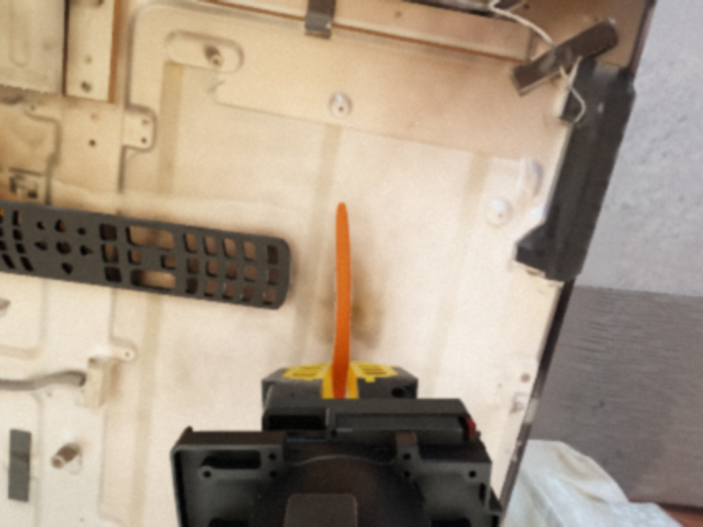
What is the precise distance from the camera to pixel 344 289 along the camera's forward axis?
0.607ft

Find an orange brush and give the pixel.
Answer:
(341, 318)

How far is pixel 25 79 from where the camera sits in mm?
208

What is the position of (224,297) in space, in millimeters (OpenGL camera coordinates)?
(-86, -23, -235)

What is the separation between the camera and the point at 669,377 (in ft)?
2.759

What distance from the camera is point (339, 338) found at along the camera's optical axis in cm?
19.2

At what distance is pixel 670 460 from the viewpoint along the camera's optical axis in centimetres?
87.5

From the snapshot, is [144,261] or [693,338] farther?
[693,338]

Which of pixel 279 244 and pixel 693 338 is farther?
pixel 693 338

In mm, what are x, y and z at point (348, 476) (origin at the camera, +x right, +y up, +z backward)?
(-1, -59, -98)

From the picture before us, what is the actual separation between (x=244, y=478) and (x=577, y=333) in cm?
90.9

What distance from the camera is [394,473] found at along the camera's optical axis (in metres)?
0.106

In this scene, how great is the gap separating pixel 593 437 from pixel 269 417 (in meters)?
1.029

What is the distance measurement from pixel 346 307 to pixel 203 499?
103mm

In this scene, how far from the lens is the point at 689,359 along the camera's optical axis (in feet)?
2.736

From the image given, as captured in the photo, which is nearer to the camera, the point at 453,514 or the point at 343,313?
the point at 453,514

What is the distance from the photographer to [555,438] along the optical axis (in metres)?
0.866
